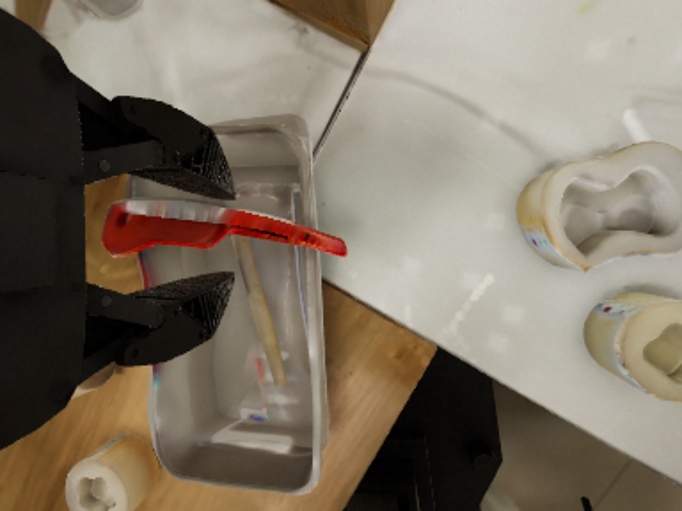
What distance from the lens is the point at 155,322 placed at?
11.1 centimetres

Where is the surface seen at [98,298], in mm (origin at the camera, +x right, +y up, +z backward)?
(-72, -13, -87)

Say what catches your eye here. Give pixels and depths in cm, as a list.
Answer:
- white silicone mold [588,210]: 21.2 cm
- cream silicone mold [658,350]: 20.7 cm
- off-white hollow cylinder [116,488]: 26.1 cm

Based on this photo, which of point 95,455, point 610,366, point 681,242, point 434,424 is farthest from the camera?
point 434,424

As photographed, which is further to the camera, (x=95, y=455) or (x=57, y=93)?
(x=95, y=455)

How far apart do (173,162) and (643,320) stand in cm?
27.6

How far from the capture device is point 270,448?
245 mm

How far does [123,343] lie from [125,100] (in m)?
0.079

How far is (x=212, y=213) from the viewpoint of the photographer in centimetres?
19.1

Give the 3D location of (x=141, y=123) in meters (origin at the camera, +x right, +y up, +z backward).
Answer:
(-0.068, 0.045, -0.101)

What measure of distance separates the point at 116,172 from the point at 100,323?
0.162 feet

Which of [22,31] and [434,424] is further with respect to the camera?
[434,424]

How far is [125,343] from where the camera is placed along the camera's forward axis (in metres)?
0.100

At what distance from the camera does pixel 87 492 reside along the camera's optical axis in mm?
278

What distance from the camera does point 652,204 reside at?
0.674 ft

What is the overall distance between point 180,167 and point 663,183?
0.270 metres

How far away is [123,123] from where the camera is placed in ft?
0.318

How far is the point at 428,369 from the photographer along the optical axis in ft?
2.355
